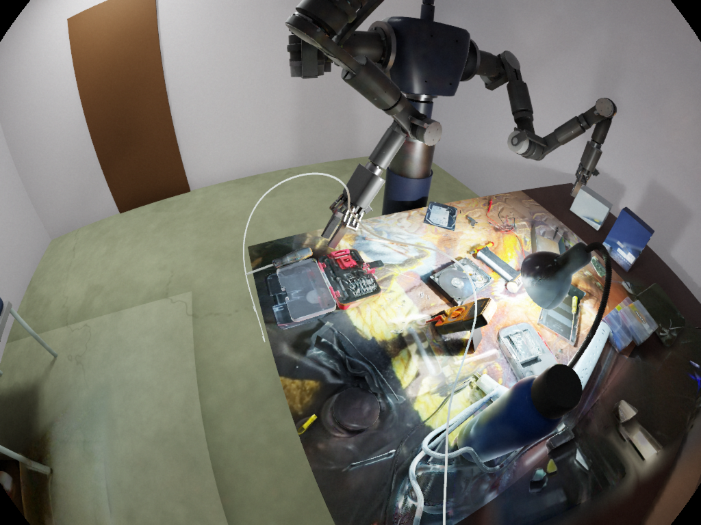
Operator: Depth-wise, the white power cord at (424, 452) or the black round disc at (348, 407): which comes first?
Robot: white power cord
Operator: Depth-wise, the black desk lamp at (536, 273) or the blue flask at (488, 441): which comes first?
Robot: blue flask
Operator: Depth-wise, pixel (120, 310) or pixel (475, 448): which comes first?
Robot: pixel (475, 448)
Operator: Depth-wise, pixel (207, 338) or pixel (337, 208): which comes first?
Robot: pixel (337, 208)
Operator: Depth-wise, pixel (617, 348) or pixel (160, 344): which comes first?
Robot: pixel (617, 348)
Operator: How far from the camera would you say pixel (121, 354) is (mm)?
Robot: 1180
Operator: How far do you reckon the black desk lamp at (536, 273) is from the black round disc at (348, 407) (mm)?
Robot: 421
